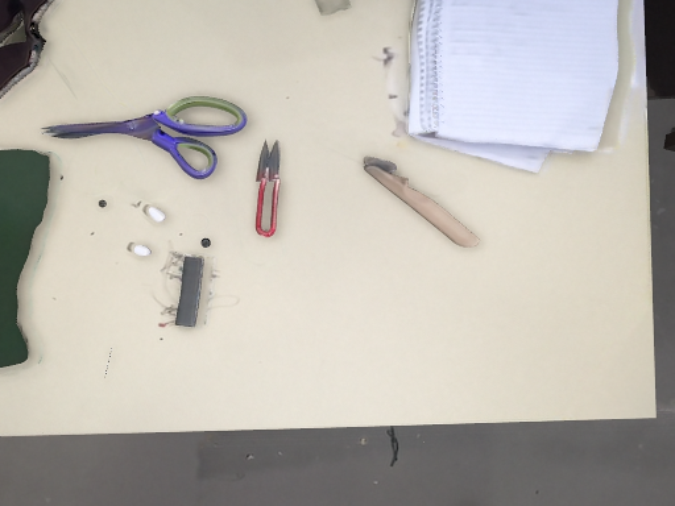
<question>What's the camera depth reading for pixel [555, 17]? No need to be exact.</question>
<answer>72 centimeters</answer>
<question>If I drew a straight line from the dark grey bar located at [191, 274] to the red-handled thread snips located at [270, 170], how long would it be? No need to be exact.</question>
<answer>14 centimeters</answer>
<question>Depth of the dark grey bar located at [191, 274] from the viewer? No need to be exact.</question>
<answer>66 centimeters</answer>
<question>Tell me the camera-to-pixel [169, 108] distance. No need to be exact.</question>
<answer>67 centimeters</answer>
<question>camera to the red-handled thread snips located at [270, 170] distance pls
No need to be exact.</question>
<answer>68 centimeters</answer>
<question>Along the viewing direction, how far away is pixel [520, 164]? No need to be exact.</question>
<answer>71 centimeters</answer>
